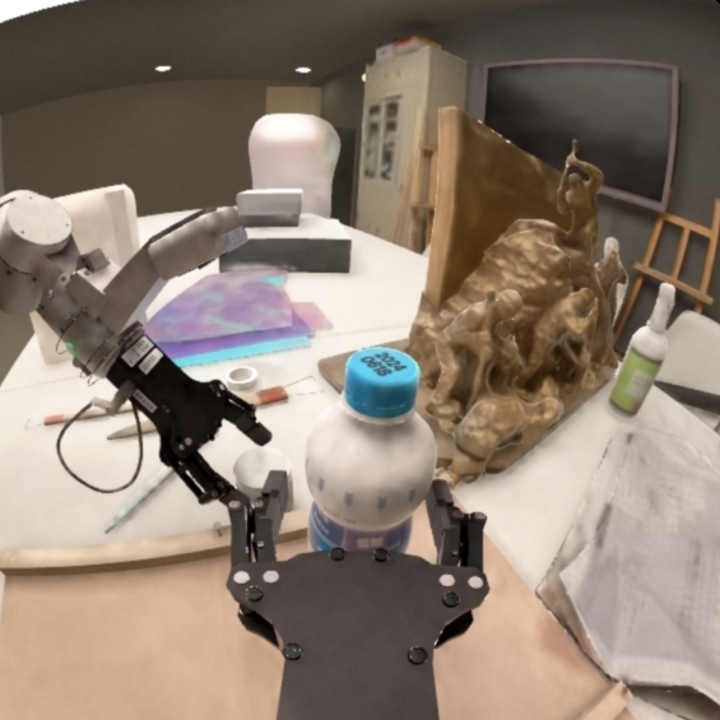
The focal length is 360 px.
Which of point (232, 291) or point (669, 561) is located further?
point (232, 291)

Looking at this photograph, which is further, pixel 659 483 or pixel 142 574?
pixel 659 483

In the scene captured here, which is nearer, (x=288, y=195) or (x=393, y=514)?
(x=393, y=514)

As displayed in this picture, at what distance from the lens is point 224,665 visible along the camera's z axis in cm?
17.2

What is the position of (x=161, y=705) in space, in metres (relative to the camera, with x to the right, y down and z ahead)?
(-0.130, 0.232, 0.132)

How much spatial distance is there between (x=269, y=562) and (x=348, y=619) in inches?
1.41

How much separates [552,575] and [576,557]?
2.9 centimetres

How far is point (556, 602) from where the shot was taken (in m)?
0.226

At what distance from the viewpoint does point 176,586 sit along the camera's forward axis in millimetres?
219

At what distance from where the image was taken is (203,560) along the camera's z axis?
0.246 metres

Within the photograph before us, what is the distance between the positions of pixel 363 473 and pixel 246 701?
0.642 feet

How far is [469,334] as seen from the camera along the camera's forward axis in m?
0.371

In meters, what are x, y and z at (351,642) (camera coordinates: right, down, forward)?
(-0.002, 0.083, 0.082)

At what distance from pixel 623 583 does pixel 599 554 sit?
0.040 m

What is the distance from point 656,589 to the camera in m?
0.207

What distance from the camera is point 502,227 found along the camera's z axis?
0.503 meters

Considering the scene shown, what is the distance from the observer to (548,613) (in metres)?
0.217
